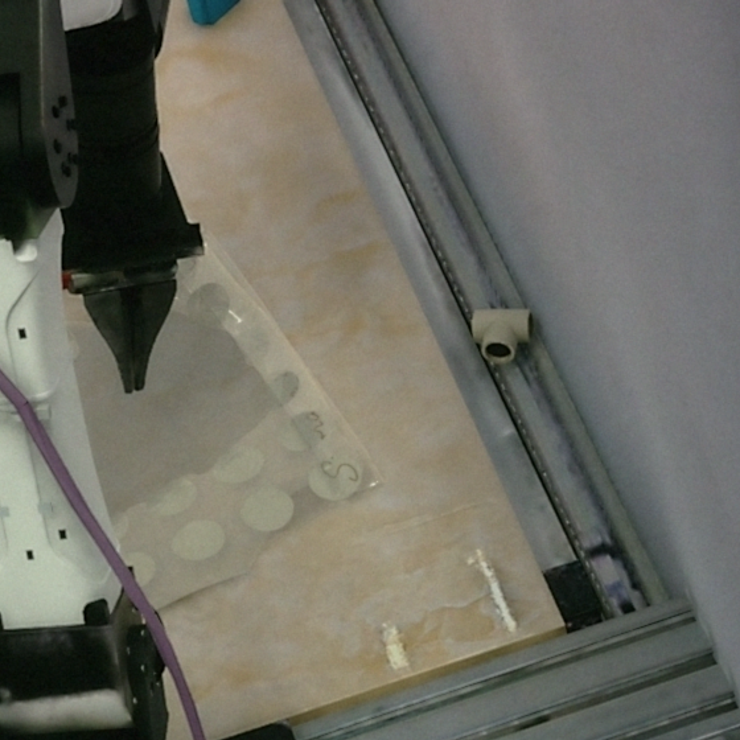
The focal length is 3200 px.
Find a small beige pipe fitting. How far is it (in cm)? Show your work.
Position in the image: (496, 332)
Opposite edges: (473, 336), (533, 336)
Apparent size = 533 - 473 = 60 px
Physical size ≈ 3.5 cm
Distance from the camera = focal length * physical size / apparent size = 3200 * 3.5 / 60 = 186.7 cm
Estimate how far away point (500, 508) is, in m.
1.708
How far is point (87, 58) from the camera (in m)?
1.675
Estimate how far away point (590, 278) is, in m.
1.602
